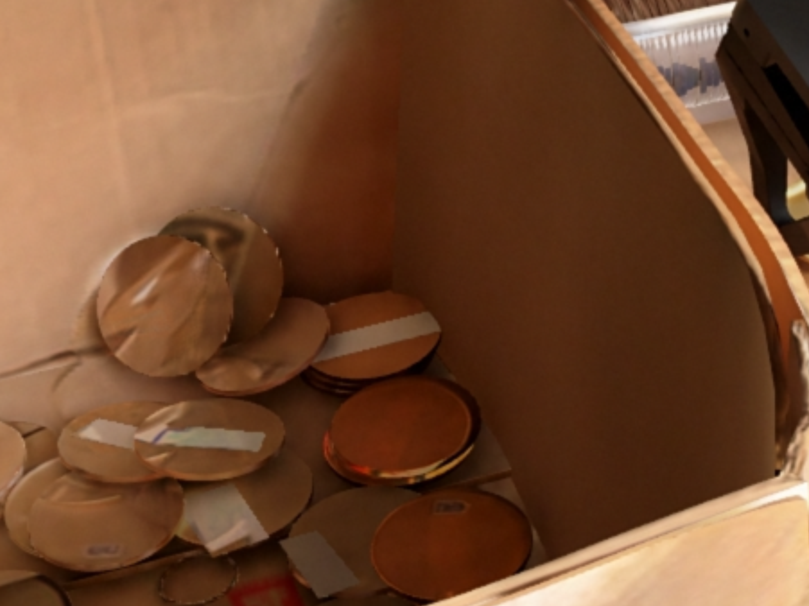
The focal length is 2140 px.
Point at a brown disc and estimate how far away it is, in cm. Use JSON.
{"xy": [232, 250], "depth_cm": 75.4}
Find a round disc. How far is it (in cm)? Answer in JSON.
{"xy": [375, 339], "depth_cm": 74.5}
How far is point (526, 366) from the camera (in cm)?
66.3
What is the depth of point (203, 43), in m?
0.74
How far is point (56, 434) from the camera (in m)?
0.73
